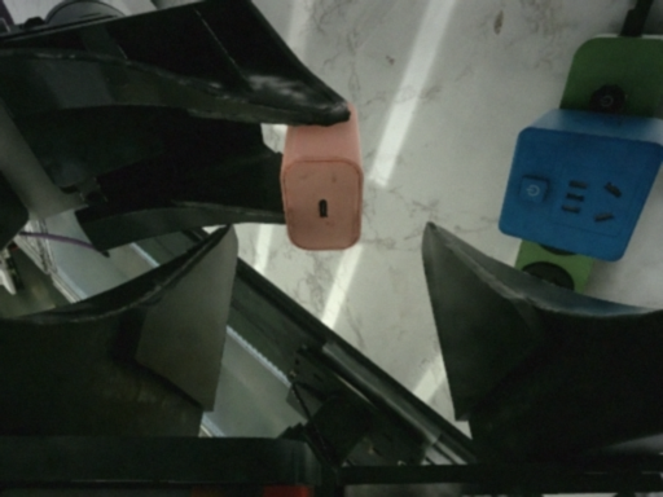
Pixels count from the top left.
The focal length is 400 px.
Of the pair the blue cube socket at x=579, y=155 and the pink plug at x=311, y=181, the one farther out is the blue cube socket.
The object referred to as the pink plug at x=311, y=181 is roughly 4.7 cm long.
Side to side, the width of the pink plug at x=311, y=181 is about 2.7 cm.
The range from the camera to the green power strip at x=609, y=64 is 21.6 cm.
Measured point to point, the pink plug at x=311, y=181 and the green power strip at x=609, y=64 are 19.3 cm apart.
